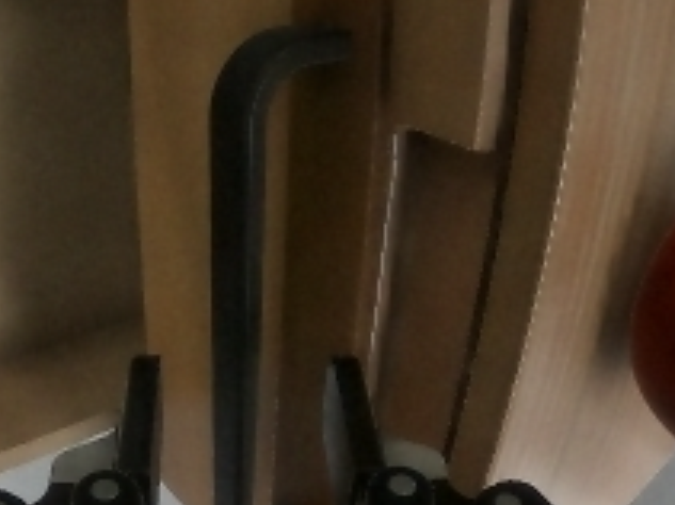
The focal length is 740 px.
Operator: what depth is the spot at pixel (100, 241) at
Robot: Roughly 38.9 cm
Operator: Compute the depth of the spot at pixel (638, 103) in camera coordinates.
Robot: Roughly 16.7 cm
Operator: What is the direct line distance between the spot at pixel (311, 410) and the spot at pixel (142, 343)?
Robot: Roughly 21.3 cm
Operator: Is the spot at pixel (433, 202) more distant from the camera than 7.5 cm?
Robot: Yes
